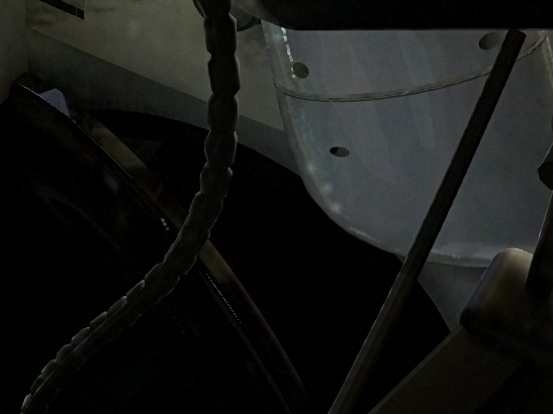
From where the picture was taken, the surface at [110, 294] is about 1116mm away.
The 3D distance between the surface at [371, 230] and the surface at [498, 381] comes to 250mm.
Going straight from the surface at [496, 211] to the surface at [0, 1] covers 481mm.
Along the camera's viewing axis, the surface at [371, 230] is 635mm out.
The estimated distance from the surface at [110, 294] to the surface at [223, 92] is 545mm.
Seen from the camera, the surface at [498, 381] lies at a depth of 388mm.
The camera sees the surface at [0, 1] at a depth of 1011mm.
